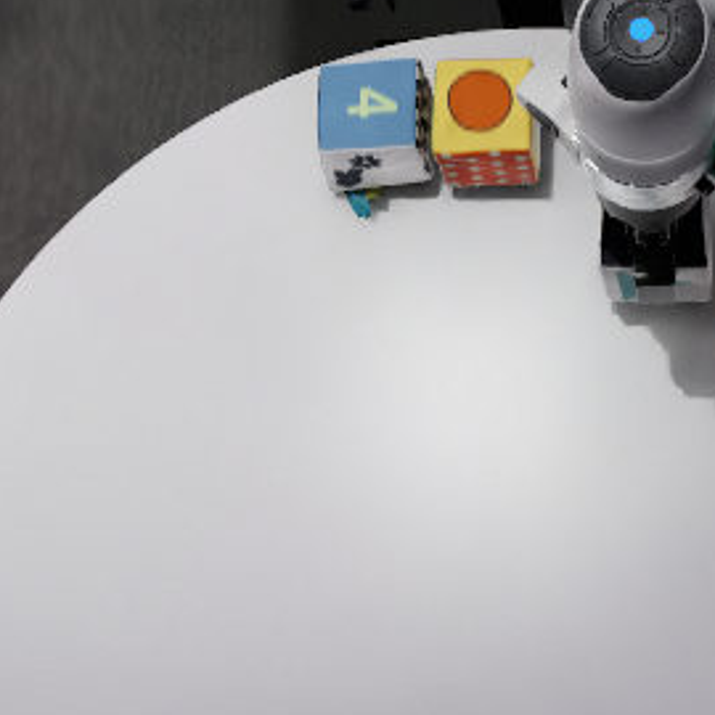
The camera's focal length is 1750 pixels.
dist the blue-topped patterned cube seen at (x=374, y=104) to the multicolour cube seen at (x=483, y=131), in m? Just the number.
0.09
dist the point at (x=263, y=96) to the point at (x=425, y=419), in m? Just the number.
0.30
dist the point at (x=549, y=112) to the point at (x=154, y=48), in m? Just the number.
1.27
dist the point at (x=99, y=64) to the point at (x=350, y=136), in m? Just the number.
1.05
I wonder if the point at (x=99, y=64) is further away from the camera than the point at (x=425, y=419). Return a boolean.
True
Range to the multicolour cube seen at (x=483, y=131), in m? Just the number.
1.30
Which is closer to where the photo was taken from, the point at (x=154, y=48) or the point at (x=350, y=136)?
point at (x=350, y=136)
